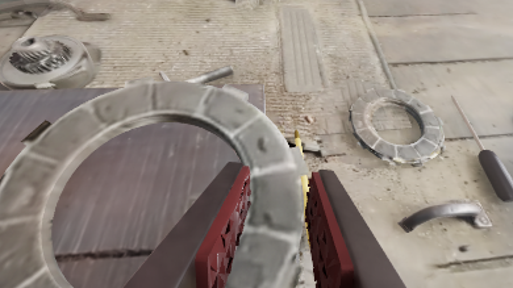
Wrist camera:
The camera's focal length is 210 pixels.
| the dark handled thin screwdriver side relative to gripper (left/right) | right |
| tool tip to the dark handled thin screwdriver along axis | 125 millimeters |
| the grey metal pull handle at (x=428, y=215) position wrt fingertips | right: 132 millimeters, down: 76 millimeters, forward: 98 millimeters |
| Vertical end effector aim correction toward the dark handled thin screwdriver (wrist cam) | down |
